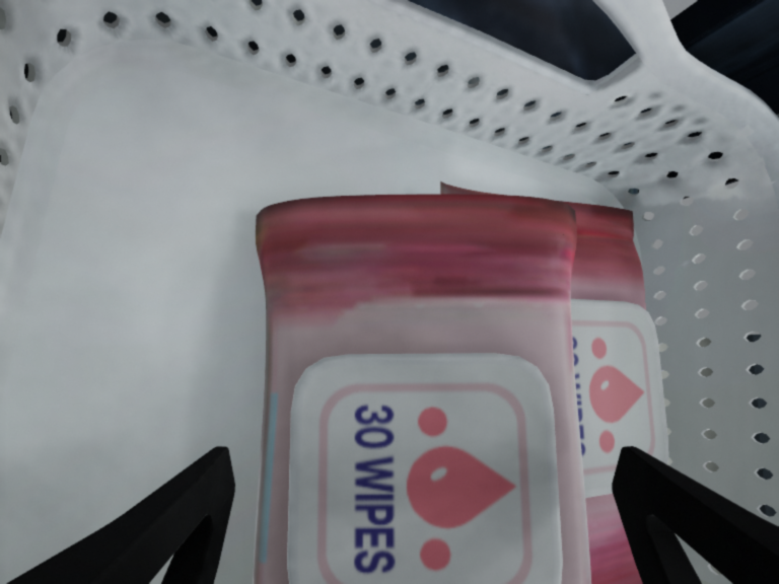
> what correction lines the end effector up with the point at 737,8? horizontal and vertical
Needs 14.9cm to the right and 11.3cm up to point at the point at 737,8.
> The point at 158,196 is on the left or the right of the end effector?
Left, no doubt.
> The point at 159,404 closer than 20cm to the fingertips? Yes or no?
Yes
> As seen by the hand camera, should the hand move up or down to line up on the point at 158,196?
That's a move up.
> Distance from the jaw tips to the point at 158,196 along the approach axis?
About 5.5cm along the axis.
